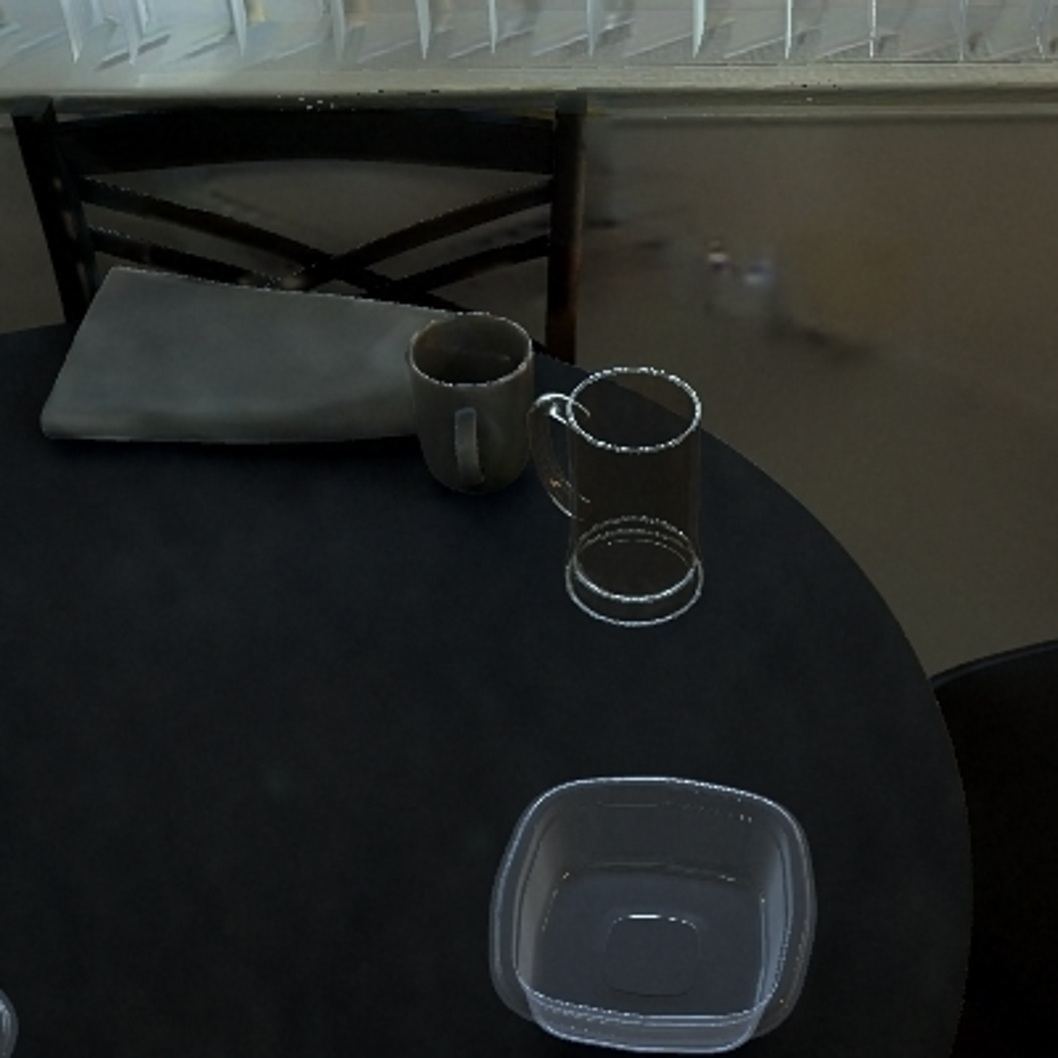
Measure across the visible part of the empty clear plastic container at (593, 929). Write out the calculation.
Real size: about 18.2 cm
Opposite edges: (489, 913), (817, 913)
Size in pixels = 817 - 489 = 328 px
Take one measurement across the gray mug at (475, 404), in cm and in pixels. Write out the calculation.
Real size: about 12.9 cm
Opposite edges: (463, 315), (488, 491)
Size in pixels = sqrt((488 - 463)^2 + (491 - 315)^2) = 178 px
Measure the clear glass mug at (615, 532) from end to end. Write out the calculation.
Real size: about 17.2 cm
Opposite edges: (612, 370), (617, 623)
Size in pixels = sqrt((617 - 612)^2 + (623 - 370)^2) = 253 px
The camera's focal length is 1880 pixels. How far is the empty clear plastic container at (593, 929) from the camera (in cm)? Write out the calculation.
Distance = focal length * real size / size in pixels = 1880 * 18.2 / 328 = 104.3 cm
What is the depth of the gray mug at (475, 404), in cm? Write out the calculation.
Distance = focal length * real size / size in pixels = 1880 * 12.9 / 178 = 136.2 cm
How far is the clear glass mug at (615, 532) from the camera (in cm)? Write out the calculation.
Distance = focal length * real size / size in pixels = 1880 * 17.2 / 253 = 127.8 cm
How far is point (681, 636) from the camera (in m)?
1.282
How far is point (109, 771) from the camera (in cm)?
118.2
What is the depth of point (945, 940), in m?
1.102
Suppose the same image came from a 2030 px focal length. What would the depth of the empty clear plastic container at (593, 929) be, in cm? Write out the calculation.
Distance = focal length * real size / size in pixels = 2030 * 18.2 / 328 = 112.6 cm
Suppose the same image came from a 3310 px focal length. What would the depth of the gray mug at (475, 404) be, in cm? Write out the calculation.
Distance = focal length * real size / size in pixels = 3310 * 12.9 / 178 = 239.9 cm
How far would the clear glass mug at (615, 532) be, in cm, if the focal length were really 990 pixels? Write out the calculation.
Distance = focal length * real size / size in pixels = 990 * 17.2 / 253 = 67.3 cm
